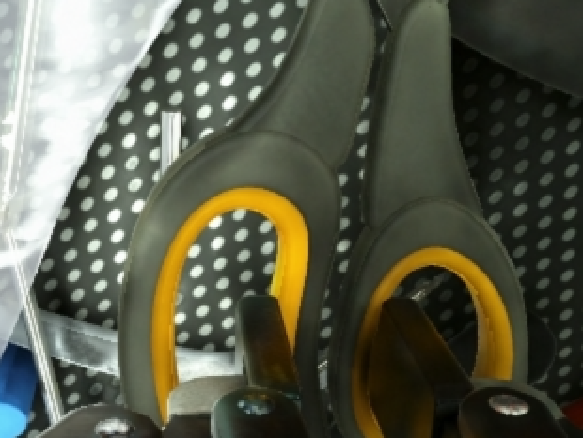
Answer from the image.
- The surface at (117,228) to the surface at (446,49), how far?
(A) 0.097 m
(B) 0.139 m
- (A)
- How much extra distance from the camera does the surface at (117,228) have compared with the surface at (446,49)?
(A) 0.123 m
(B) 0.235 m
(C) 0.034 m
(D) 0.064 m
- (D)
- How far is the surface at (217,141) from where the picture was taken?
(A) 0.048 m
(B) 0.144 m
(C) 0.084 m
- (B)
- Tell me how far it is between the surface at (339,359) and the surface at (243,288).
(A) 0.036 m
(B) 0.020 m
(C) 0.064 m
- (C)
